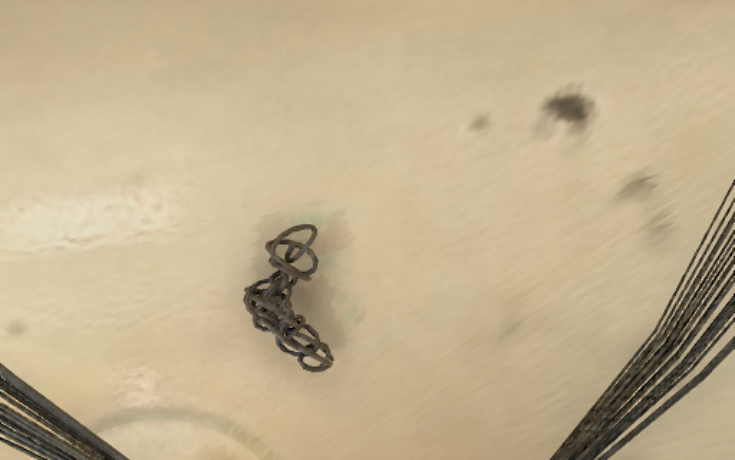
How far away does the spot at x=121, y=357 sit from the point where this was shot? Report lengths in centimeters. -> around 15.2 cm
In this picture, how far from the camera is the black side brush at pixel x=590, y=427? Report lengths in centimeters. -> around 9.7 cm
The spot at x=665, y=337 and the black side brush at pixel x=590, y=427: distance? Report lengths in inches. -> around 0.6 in
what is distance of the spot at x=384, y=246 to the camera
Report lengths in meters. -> around 0.150 m
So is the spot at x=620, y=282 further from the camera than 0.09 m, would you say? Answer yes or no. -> yes
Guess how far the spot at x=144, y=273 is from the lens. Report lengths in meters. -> around 0.149 m
